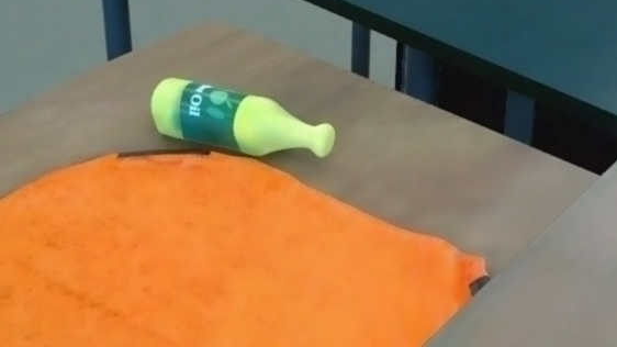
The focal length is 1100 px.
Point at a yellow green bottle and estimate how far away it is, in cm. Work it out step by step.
Position in the image: (255, 127)
Opposite edges: (151, 102), (333, 143)
Apparent span = √((333 − 151)² + (143 − 102)²) = 187 px
True span ≈ 10.7 cm
Distance = focal length × true span ÷ apparent span = 1100 × 10.7 ÷ 187 = 62.9 cm
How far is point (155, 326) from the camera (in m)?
0.490
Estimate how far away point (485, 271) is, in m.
0.526
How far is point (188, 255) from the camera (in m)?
0.536
